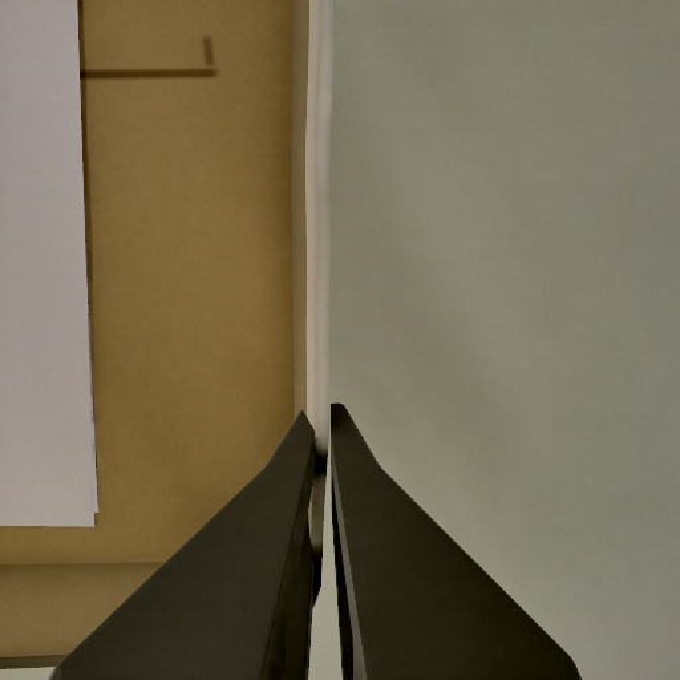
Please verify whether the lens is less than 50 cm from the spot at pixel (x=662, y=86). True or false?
true
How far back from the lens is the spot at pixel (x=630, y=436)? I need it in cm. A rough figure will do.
roughly 32 cm
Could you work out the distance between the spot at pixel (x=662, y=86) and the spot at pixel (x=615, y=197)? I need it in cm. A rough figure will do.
roughly 8 cm
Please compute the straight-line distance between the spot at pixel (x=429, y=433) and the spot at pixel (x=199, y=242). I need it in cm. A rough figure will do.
roughly 24 cm
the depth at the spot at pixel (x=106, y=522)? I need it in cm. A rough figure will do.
roughly 12 cm
